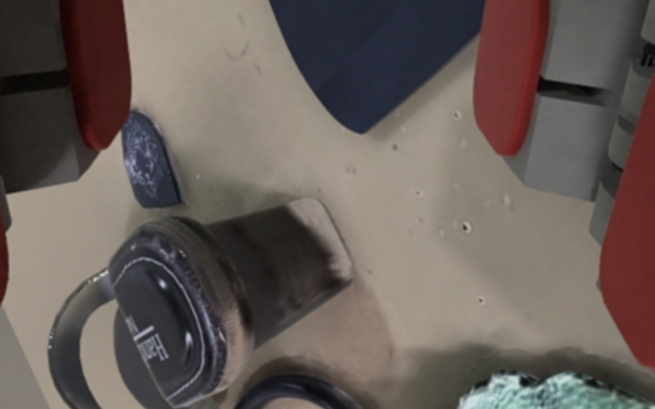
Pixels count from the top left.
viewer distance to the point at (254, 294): 19.6 cm.
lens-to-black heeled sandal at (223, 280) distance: 18.5 cm.
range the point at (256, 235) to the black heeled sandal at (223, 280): 2.5 cm.
